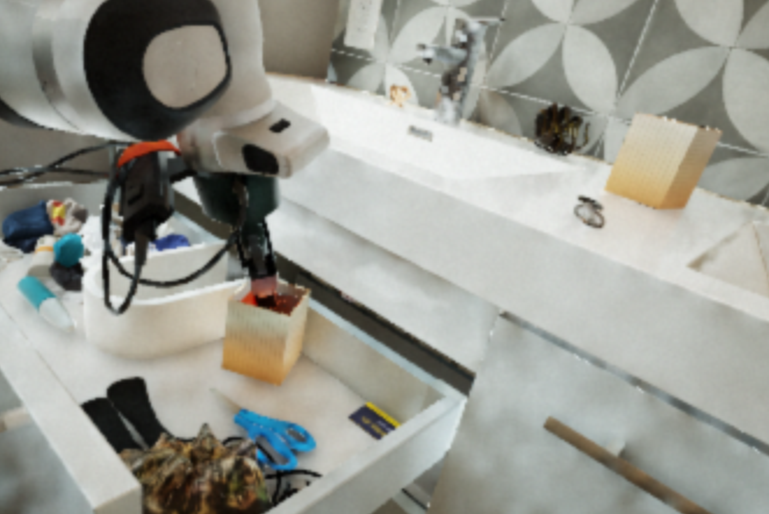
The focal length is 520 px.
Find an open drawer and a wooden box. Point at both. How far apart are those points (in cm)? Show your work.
Open drawer: at (17, 410), depth ~ 24.1 cm
Wooden box: at (653, 154), depth ~ 52.4 cm
Gap across the image ~ 49.9 cm
Depth gap = 52.4 - 24.1 = 28.3 cm
Distance = sqrt(gap across the image**2 + depth gap**2) = sqrt(49.9**2 + 28.3**2) = 57.4 cm
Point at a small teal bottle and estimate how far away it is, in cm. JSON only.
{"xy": [33, 291], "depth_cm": 60.6}
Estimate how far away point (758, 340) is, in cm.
29.8
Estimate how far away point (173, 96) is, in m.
0.328
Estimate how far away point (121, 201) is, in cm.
42.5
